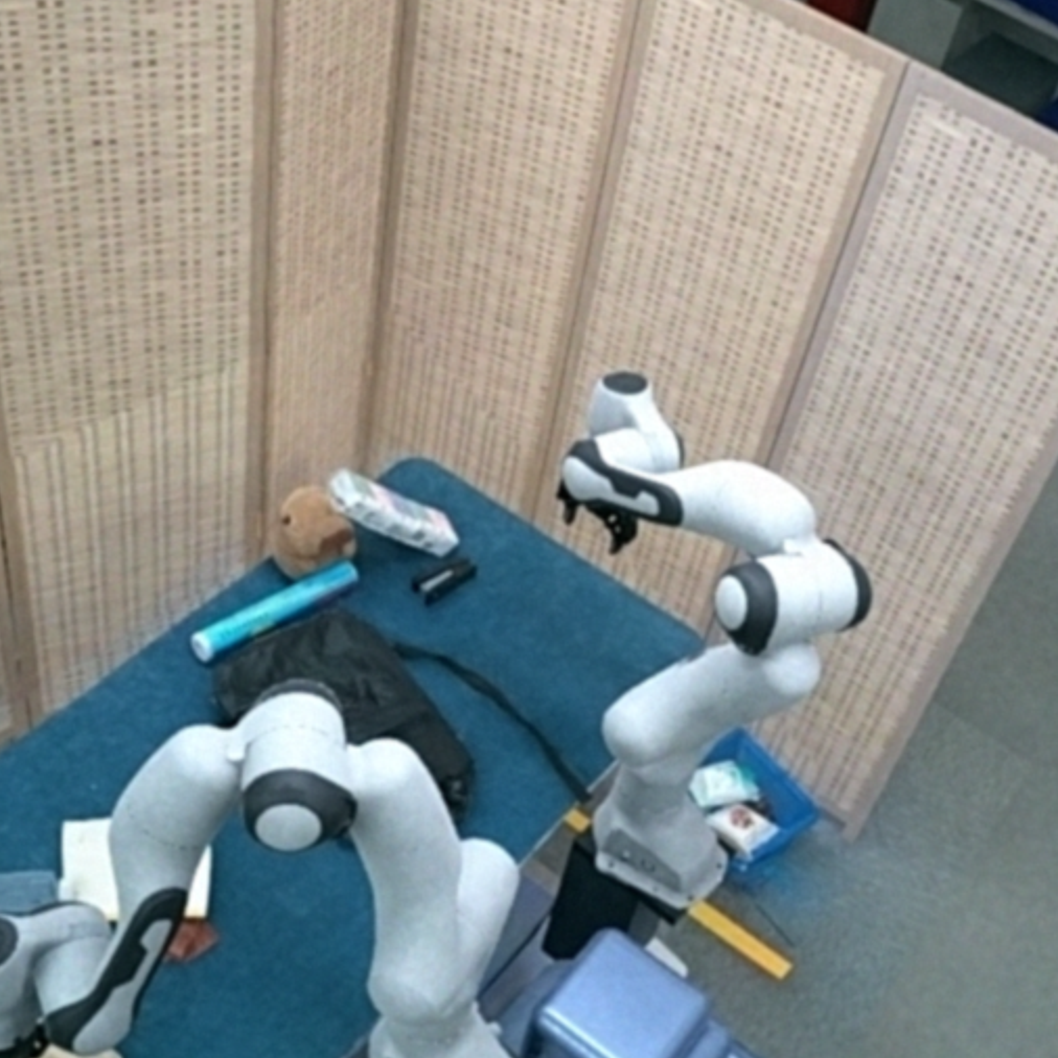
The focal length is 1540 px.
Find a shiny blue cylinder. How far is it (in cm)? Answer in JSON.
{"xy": [289, 607], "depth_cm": 259.4}
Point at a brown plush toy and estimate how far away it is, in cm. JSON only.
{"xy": [308, 550], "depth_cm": 260.0}
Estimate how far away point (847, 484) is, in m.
2.936
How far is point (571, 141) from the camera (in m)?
2.833
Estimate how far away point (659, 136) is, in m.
2.741
